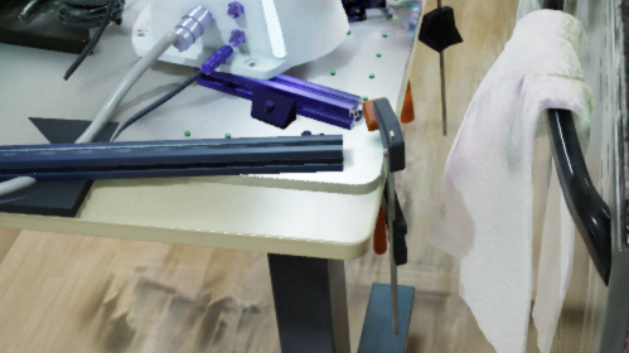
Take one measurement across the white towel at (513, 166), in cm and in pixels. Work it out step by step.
Physical size ~ 32.6 cm
Edges: (472, 311), (558, 10)
Apparent size = sqrt((558 - 472)**2 + (311 - 10)**2) = 313 px
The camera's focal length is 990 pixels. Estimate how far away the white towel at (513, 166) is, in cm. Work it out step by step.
Distance from the camera = focal length * physical size / apparent size = 990 * 32.6 / 313 = 103.1 cm
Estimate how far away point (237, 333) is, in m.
1.801
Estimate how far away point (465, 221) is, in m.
1.040
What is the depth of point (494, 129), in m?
0.948
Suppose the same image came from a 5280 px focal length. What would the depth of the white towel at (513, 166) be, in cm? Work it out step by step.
Distance from the camera = focal length * physical size / apparent size = 5280 * 32.6 / 313 = 549.9 cm
